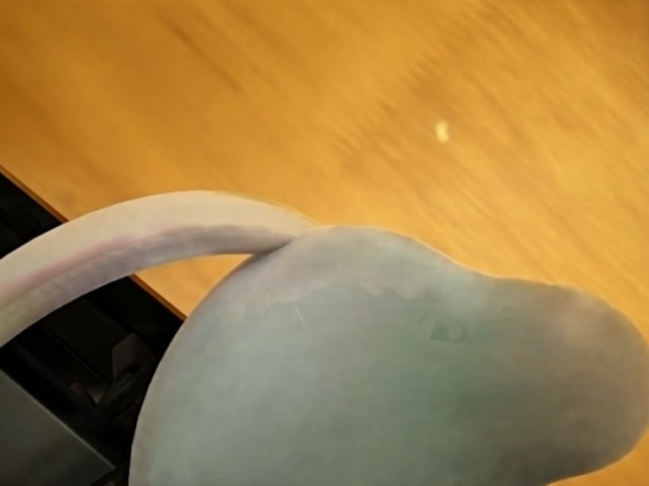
Q: I need to know which is nearer the camera, pixel <511, 418> or pixel <553, 212>. Tell me briefly.
A: pixel <511, 418>
Q: I need to know which is nearer the camera, the hand controller @ <323, 405> or pixel <544, 273>. Tell me briefly.
A: the hand controller @ <323, 405>
Q: I need to know which is nearer the camera, pixel <198, 196> or pixel <609, 407>. Tell me briefly.
A: pixel <609, 407>
Q: Does the gap between the lens and pixel <276, 472> exceed 100 millimeters?
A: no
Q: Give an estimate of the distance between the hand controller @ <323, 405> and pixel <276, 472>. Use mm. Tell me briefly.
A: approx 9 millimeters
Q: Checking: how far is pixel <428, 396> from my camera right now? Use mm. Tell me briefly.
A: Looks like 79 millimeters.
Q: distance pixel <428, 396> and pixel <511, 418>
Use mm. Answer in a sentence.
A: I get 9 millimeters.
Q: Can you measure pixel <609, 407> to pixel <553, 212>? Use mm. Tell me briefly.
A: approx 165 millimeters
